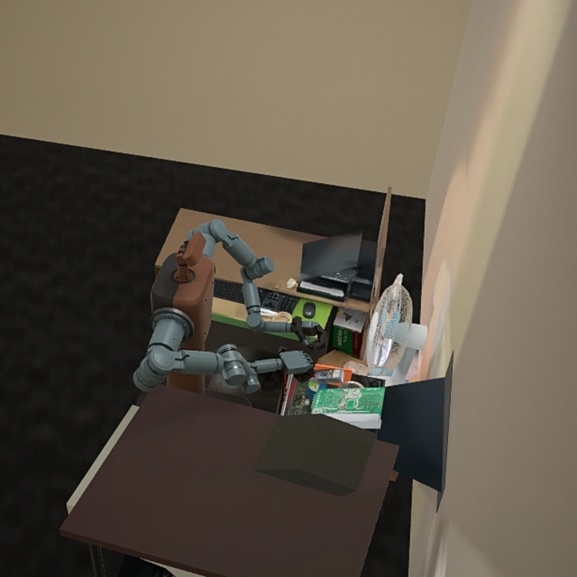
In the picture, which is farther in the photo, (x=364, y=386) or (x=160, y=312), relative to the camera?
(x=364, y=386)

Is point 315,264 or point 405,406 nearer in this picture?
point 405,406

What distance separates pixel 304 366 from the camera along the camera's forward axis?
10.217 ft

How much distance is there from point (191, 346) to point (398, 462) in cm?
90.6

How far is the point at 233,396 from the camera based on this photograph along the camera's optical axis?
3.667 metres

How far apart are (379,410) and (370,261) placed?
938mm

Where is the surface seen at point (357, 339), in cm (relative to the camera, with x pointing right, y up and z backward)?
(33.8, -24.9, -381.0)

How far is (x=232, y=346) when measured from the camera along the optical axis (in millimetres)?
2832

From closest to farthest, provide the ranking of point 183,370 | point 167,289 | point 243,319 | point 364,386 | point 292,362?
point 183,370 → point 167,289 → point 292,362 → point 364,386 → point 243,319

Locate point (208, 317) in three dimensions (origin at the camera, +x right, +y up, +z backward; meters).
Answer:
(-0.313, -0.115, -3.049)

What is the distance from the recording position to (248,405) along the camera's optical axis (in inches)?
143.04

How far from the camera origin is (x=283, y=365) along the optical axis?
3.114m

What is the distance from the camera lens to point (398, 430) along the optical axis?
3076 mm

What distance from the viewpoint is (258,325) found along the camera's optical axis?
10.840 ft

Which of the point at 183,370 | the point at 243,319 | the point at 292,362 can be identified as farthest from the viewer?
the point at 243,319

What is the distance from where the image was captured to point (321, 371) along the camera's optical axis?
3.298m

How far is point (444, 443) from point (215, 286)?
4.431 feet

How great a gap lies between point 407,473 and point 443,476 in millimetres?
139

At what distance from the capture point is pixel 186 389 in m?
3.227

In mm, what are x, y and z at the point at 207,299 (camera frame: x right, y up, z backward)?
(-306, -43, -2951)

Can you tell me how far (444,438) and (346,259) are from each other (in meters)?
1.104

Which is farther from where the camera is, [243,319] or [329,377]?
[243,319]

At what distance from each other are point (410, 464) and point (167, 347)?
3.350 ft
